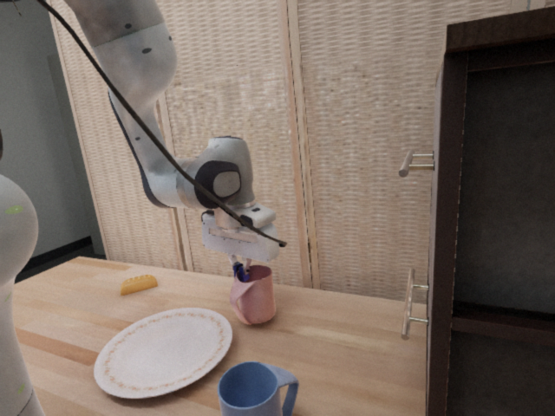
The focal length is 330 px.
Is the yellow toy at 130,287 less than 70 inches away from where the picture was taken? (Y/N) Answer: Y
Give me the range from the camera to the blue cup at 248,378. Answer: 18.2 inches
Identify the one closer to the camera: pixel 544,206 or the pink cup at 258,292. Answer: pixel 544,206
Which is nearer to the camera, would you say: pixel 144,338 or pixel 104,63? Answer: pixel 104,63
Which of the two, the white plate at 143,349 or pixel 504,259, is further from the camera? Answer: the white plate at 143,349
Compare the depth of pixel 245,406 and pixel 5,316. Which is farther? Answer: pixel 245,406
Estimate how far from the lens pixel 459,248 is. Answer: 11.1 inches
